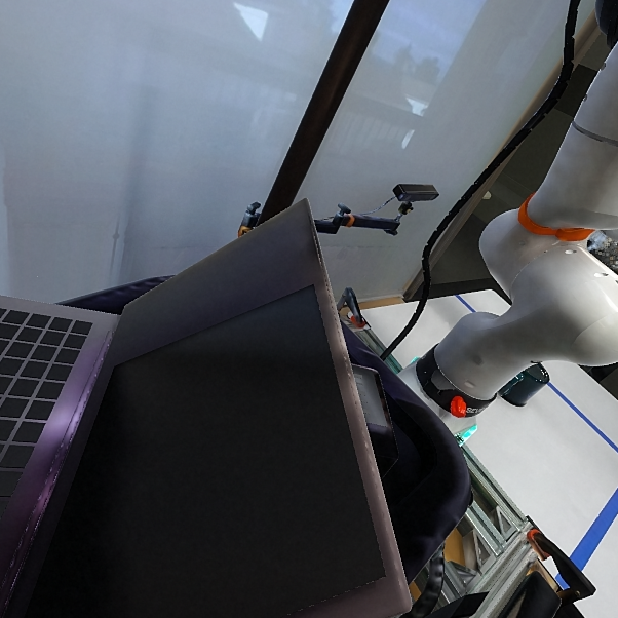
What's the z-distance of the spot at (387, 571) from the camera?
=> 14.3 centimeters
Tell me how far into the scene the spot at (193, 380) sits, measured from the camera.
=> 26.8 centimeters
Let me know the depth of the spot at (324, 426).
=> 18.9 centimeters
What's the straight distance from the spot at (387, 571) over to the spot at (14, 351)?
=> 34.5 centimeters
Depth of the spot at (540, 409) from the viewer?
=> 97.8 centimeters
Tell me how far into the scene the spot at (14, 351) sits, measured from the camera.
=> 34.2 centimeters
